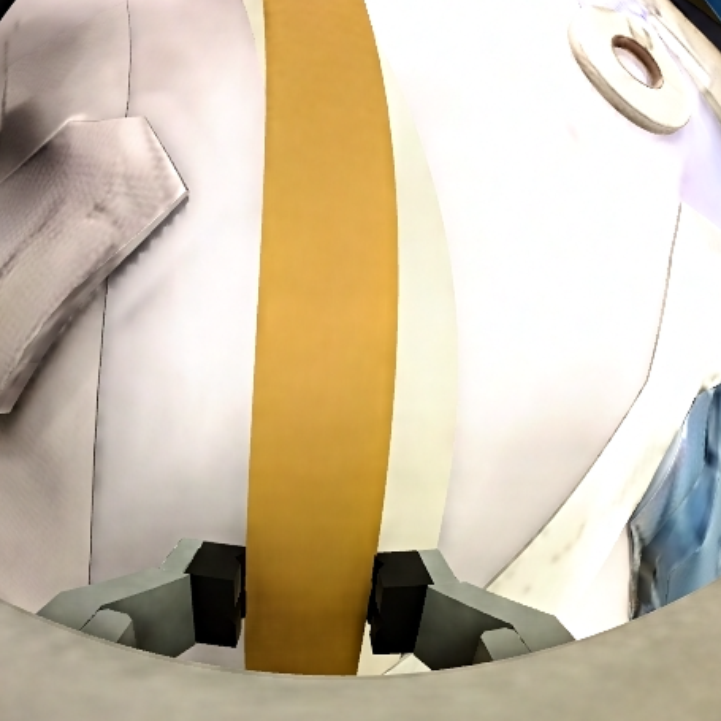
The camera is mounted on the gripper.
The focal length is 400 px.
Question: Under 10 inches from the camera, the white tape roll at (606, 68)?
Answer: Yes

Question: How far does the camera sit from the long curved strip at (311, 276) (inches)? No need to be exact.
Answer: Roughly 3 inches

Question: Find the depth of the spot at (358, 303). [inches] No need to be exact.
Answer: Roughly 3 inches

